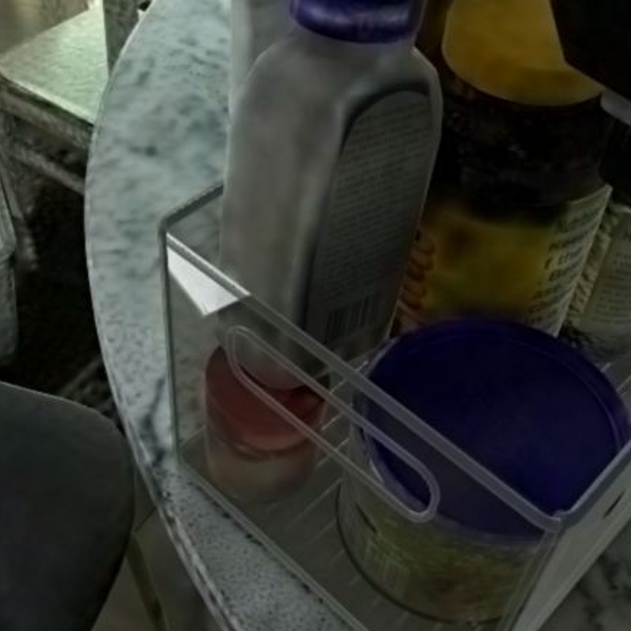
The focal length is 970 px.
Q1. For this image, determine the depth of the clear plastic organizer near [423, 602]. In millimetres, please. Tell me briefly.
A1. Somewhere near 301mm.

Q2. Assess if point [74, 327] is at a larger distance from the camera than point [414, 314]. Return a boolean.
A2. True

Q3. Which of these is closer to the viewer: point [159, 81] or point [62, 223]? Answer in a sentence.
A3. The nearer one is point [159, 81].

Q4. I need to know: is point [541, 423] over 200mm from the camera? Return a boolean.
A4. True

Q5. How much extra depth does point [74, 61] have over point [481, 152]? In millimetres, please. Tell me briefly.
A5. 1086mm, approximately.

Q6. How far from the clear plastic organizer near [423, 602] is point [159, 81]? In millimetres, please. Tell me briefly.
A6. About 373mm, straight-line.

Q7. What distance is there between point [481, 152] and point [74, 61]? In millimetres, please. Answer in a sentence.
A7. It comes to 1202mm.

